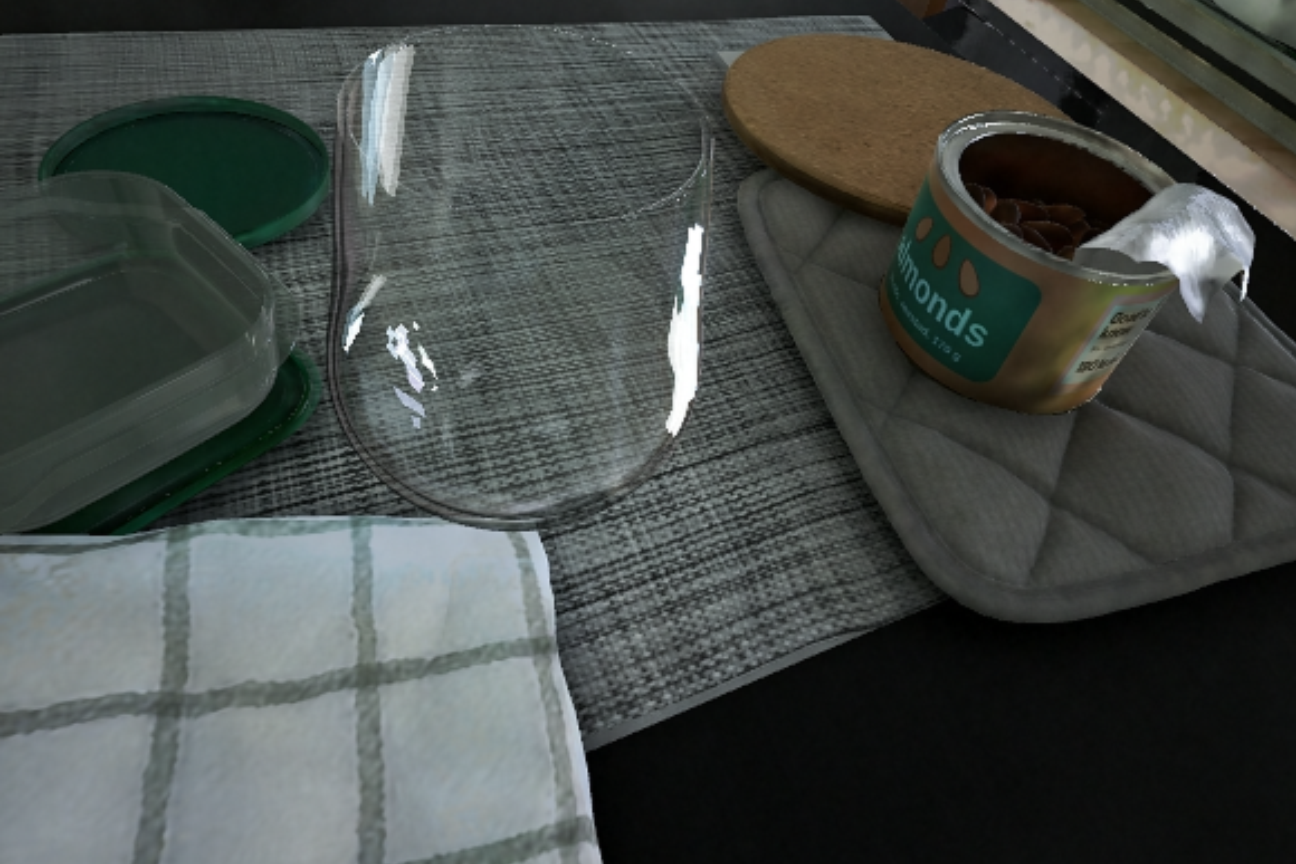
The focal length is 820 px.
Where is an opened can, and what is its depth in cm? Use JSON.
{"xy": [1024, 336], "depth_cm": 24.5}
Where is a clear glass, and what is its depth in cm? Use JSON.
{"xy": [586, 266], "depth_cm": 14.4}
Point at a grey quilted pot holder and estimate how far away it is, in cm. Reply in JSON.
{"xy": [1066, 510], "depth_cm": 24.9}
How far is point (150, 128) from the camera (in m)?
0.29
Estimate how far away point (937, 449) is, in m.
0.25
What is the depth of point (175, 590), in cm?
17.3
